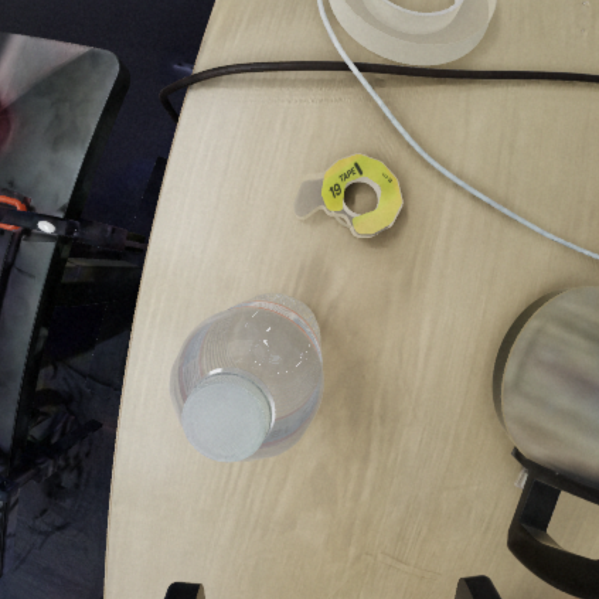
Q: Would you say the spot at pixel (217, 408) sits under 0.07m away from the camera? (yes/no)
A: No
Q: Depth ordering question: the spot at pixel (105, 343) in front of the small yellow tape roll at (317, 191) relative to the camera? (yes/no)
A: No
Q: Of the two, the spot at pixel (3, 408) and the spot at pixel (91, 6), which is closest to the camera?
A: The spot at pixel (3, 408)
Q: Quick check: how far is the small yellow tape roll at (317, 191) from the spot at pixel (105, 343) in m?
A: 0.915m
Q: What depth does the camera see the spot at pixel (111, 31) at in m?
A: 1.126m
Q: Is the spot at pixel (98, 577) more distant from the camera than 0.5m? (yes/no)
A: Yes
Q: How far away does the spot at pixel (112, 61) sit from the point where this was shot in m?
A: 0.367m
Q: Can you measure the spot at pixel (3, 408) to the spot at pixel (91, 6) in m?
A: 1.271m
